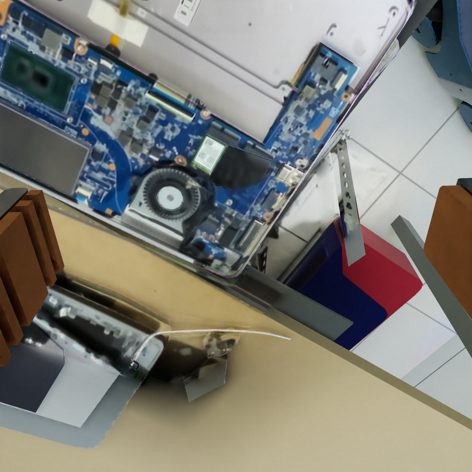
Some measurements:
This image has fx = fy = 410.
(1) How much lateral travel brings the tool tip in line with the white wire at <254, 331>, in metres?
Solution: right by 0.017 metres
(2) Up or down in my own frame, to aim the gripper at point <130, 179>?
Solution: down
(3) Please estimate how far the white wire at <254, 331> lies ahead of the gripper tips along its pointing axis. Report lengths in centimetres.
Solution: 19.7 centimetres
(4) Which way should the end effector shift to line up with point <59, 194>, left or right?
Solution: left
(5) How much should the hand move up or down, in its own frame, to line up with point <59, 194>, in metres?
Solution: down by 0.093 metres
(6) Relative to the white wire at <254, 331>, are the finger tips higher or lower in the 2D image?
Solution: higher
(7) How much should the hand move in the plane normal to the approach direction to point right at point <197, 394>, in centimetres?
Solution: left by 3.7 centimetres / down by 30.8 centimetres
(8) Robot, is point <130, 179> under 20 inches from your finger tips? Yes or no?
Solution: yes
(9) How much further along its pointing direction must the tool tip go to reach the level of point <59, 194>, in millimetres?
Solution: 207 millimetres
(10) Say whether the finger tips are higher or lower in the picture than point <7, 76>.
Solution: lower
